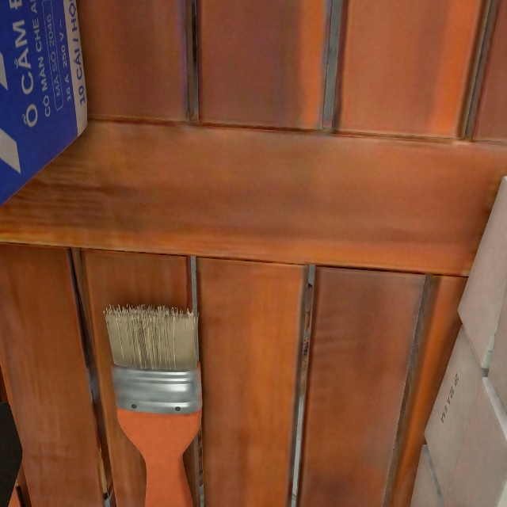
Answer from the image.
Should the hand be moved left or right to match up with the orange handled paint brush located at (158, 356)?
=> Left.
How far are the gripper fingertips from point (273, 417)? Round it.
=> 15 cm.
Is the gripper pointing at point (386, 326) tightly enough, meaning within 4 cm? Answer yes or no.
=> No.
The orange handled paint brush located at (158, 356) — how far ahead of the fingertips along the approach axis? Round it.
=> 10 cm.
